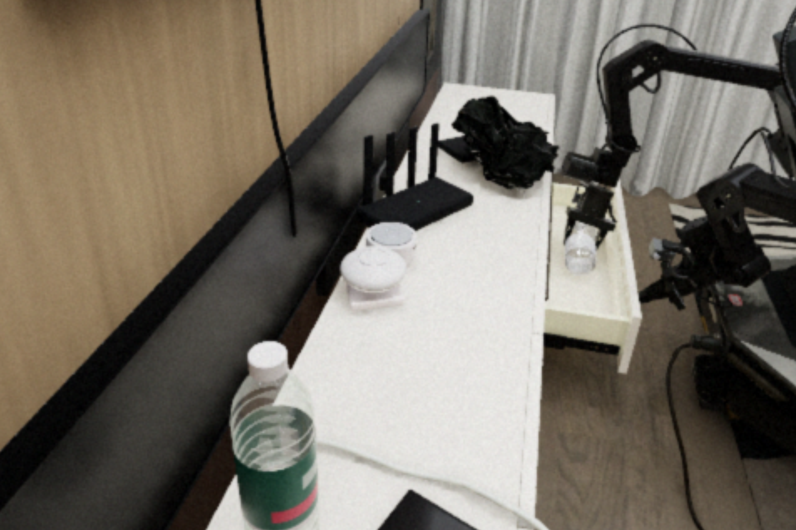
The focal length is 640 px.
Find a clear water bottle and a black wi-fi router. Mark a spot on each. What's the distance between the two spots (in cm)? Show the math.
Clear water bottle: pixel (263, 460), depth ≈ 50.6 cm
Black wi-fi router: pixel (443, 194), depth ≈ 118.1 cm
Gap in the image plane ≈ 28.3 cm
Depth gap = 118.1 - 50.6 = 67.5 cm
Total distance = sqrt(gap in the image plane^2 + depth gap^2) = sqrt(28.3^2 + 67.5^2) = 73.2 cm
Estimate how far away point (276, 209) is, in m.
0.799
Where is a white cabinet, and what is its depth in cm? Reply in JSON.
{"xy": [529, 504], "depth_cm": 66.0}
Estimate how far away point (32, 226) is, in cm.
43.9
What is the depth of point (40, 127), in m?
0.434
